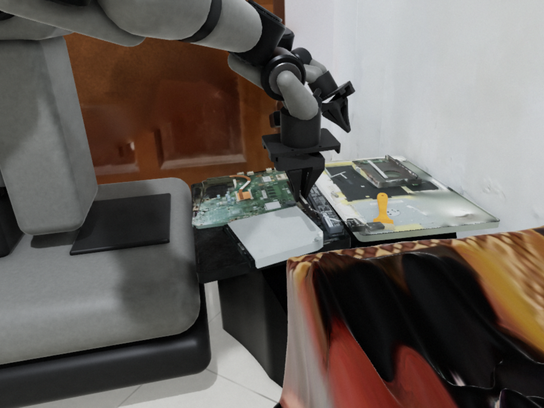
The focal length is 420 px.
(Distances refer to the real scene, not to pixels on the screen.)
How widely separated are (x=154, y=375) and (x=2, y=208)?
1.130ft

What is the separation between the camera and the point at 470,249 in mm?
378

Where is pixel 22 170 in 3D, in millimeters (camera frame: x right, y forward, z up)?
(-351, 602, 47)

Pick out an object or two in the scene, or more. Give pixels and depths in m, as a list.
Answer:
- orange brush [389, 222]: 0.659 m
- drive tray [374, 165]: 0.875 m
- light grey optical drive [255, 236]: 0.623 m

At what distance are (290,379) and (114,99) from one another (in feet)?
3.100

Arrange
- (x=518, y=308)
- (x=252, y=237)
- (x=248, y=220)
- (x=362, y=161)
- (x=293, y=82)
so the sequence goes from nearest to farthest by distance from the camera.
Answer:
(x=518, y=308) < (x=293, y=82) < (x=252, y=237) < (x=248, y=220) < (x=362, y=161)

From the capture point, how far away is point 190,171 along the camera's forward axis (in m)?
1.200

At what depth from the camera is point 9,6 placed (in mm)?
267

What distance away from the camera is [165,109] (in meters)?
1.118

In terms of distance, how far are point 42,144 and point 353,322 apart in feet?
1.644

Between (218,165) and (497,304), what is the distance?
37.64 inches

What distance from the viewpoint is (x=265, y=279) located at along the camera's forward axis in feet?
1.956

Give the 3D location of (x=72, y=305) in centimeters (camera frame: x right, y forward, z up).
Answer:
(-25.8, 55.1, -13.2)

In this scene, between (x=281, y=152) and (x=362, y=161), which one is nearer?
(x=281, y=152)

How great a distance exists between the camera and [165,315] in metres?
0.567

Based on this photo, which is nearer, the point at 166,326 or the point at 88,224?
the point at 166,326

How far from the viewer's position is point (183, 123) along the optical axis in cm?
114.3

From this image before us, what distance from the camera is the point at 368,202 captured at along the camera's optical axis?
29.42 inches
